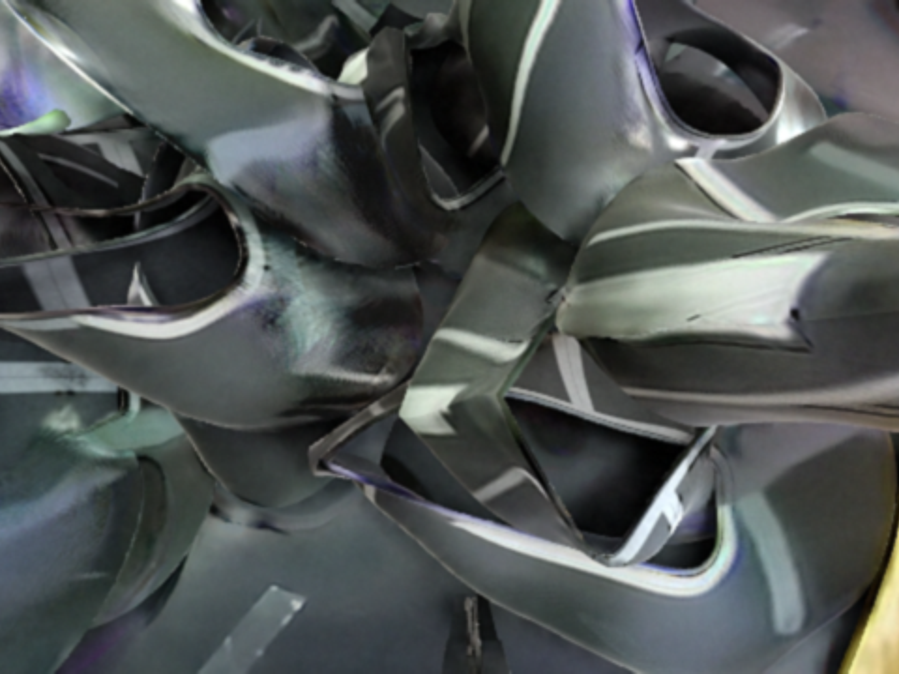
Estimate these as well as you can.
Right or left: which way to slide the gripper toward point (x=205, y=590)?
Going by the photo, left.
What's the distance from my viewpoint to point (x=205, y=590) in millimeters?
It's about 184mm away.
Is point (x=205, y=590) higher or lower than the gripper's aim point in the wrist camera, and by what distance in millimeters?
6mm up in the tool frame.
